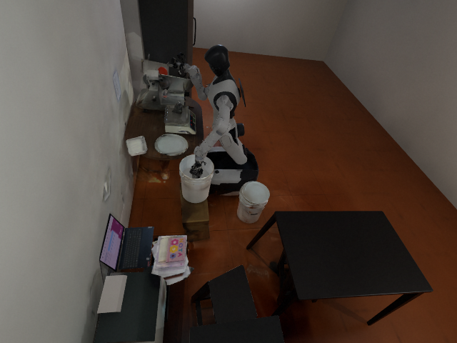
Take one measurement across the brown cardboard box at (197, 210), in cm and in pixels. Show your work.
Actual span ≈ 25.0 cm
Edges: (181, 212), (208, 210)
Span in the image = √((208 − 181)² + (212 − 210)²) = 27 px
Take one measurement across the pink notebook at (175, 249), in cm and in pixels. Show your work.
Actual span ≈ 18.9 cm
Edges: (175, 261), (176, 238)
Span in the image = √((176 − 175)² + (261 − 238)²) = 23 px
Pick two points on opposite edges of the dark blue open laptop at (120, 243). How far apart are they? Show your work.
Actual span ≈ 36.7 cm
Edges: (103, 240), (151, 250)
Span in the image = √((151 − 103)² + (250 − 240)²) = 49 px
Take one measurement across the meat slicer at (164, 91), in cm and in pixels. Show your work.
Actual span ≈ 55.1 cm
Edges: (162, 110), (168, 61)
Span in the image = √((168 − 162)² + (110 − 61)²) = 49 px
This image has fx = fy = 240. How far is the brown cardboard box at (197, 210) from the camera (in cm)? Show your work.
Distance = focal length × actual span / span in the image = 240 × 25.0 / 27 = 222.2 cm
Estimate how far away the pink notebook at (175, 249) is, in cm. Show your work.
Distance = focal length × actual span / span in the image = 240 × 18.9 / 23 = 197.2 cm
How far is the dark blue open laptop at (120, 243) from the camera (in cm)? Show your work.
Distance = focal length × actual span / span in the image = 240 × 36.7 / 49 = 179.8 cm
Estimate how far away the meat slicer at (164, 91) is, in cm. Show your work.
Distance = focal length × actual span / span in the image = 240 × 55.1 / 49 = 269.9 cm
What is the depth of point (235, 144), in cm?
261.1
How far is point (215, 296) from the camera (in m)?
1.564
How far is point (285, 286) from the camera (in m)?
2.049
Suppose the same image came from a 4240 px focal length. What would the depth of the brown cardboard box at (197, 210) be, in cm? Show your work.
Distance = focal length × actual span / span in the image = 4240 × 25.0 / 27 = 3925.9 cm
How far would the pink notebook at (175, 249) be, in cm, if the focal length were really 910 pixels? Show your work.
Distance = focal length × actual span / span in the image = 910 × 18.9 / 23 = 747.8 cm
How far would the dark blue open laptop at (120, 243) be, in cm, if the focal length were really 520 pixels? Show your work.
Distance = focal length × actual span / span in the image = 520 × 36.7 / 49 = 389.5 cm
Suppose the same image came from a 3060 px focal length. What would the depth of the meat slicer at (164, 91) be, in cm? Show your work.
Distance = focal length × actual span / span in the image = 3060 × 55.1 / 49 = 3440.9 cm
